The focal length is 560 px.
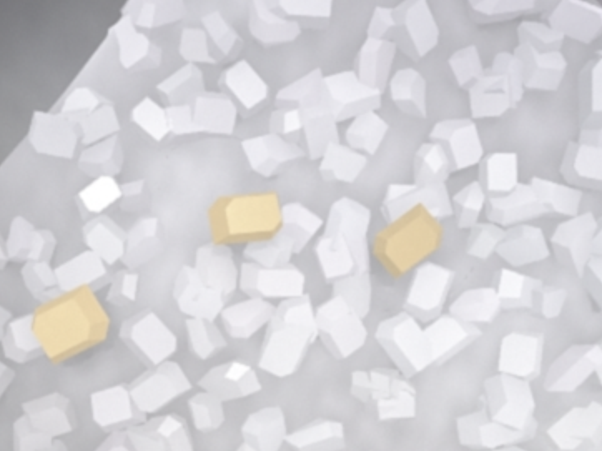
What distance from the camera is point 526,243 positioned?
0.16 meters

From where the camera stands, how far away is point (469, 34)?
0.16 m

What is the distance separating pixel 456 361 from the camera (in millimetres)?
157

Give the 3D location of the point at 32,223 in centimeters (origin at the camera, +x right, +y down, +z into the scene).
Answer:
(-6.8, -0.1, 13.1)

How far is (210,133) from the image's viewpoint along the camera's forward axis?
14.5cm

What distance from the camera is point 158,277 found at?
0.14m

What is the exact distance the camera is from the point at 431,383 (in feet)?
0.51

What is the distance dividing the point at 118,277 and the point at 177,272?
15 mm

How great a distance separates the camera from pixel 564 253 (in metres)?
0.16

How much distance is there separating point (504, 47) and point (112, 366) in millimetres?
130

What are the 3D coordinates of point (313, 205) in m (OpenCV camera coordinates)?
(0.001, -0.004, 0.152)

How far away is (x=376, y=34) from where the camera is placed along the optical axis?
0.510 ft

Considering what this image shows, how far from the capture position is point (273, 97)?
15.1cm

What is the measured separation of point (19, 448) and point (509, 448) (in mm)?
126

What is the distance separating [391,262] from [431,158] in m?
0.03

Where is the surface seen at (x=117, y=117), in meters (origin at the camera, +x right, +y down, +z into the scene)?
(-0.047, -0.027, 0.139)
